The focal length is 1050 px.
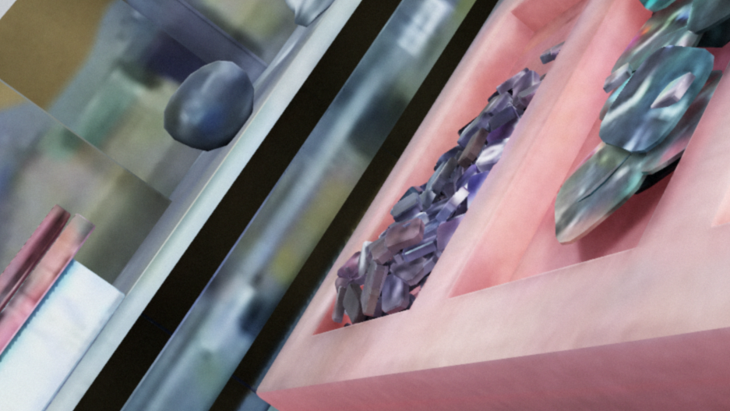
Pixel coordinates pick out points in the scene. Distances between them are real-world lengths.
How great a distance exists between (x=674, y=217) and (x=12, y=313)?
163.5 cm

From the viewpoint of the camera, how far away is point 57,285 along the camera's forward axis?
5.802 ft

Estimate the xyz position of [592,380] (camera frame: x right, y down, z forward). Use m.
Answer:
(0.046, 0.036, 0.214)

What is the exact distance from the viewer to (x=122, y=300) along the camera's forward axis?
1811mm

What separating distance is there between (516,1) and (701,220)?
27.5cm

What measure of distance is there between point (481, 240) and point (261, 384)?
0.15m

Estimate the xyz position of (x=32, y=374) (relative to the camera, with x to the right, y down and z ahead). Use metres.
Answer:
(-0.545, 0.277, 1.729)

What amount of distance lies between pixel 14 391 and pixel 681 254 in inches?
65.80

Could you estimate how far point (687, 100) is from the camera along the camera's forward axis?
0.25 m

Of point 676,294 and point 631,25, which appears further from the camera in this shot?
point 631,25

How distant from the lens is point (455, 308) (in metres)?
0.28

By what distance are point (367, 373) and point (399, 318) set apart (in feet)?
0.06

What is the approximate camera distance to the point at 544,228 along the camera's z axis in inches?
11.81

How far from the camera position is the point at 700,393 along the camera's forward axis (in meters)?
0.19

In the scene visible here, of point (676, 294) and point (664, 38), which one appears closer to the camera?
point (676, 294)

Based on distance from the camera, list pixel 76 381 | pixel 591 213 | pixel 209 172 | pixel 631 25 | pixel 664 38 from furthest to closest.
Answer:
pixel 209 172
pixel 76 381
pixel 631 25
pixel 664 38
pixel 591 213

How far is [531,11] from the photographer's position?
1.465ft

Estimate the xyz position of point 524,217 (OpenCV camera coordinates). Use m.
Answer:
(0.046, 0.003, 0.305)

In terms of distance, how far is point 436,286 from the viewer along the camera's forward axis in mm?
302

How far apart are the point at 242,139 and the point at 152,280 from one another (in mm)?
302

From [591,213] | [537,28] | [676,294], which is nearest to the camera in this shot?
[676,294]

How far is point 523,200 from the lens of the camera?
0.31 m

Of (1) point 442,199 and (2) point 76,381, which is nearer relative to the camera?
(1) point 442,199
